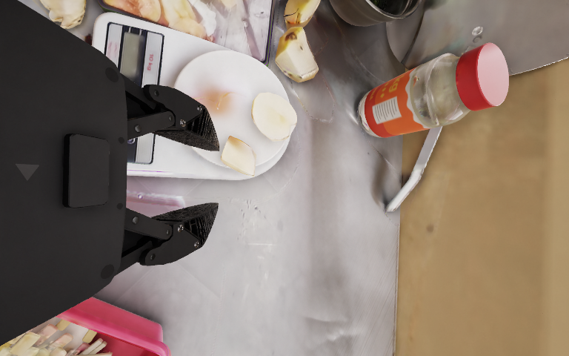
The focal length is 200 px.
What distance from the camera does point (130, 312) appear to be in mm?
237

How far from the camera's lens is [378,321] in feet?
1.31

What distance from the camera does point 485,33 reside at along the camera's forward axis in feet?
0.95

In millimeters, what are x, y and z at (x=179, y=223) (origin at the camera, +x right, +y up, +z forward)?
(-67, -29, 126)

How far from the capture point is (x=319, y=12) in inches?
13.63

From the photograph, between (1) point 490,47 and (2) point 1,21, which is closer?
(2) point 1,21

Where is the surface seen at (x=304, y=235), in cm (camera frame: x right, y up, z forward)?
(3.3, -9.7, 33.5)

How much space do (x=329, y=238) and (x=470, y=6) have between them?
427 millimetres

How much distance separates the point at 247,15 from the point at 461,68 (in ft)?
0.95

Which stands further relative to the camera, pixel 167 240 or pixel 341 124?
pixel 341 124

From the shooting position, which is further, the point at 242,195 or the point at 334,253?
the point at 334,253

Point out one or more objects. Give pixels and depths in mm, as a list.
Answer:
- apple wedge (234,154): 236 mm
- cut apple (267,119): 243 mm
- clear container (415,108): 278 mm
- pale pink block (47,333): 198 mm

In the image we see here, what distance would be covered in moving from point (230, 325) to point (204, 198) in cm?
19.0

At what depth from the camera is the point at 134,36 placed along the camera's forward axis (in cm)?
22.7

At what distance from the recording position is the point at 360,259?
0.38 m

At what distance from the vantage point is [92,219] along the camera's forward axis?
6.3 centimetres

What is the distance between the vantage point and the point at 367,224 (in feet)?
1.28

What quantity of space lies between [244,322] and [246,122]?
29.3 centimetres
